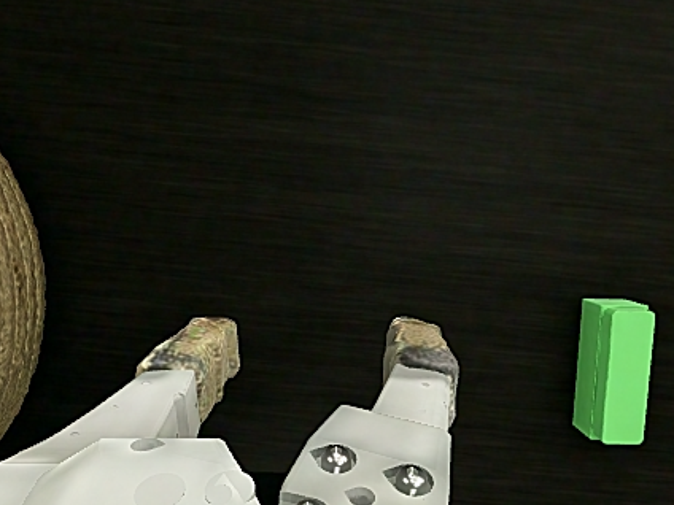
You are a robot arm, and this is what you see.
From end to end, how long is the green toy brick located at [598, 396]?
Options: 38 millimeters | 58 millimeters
58 millimeters
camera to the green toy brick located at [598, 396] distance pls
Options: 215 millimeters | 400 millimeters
215 millimeters
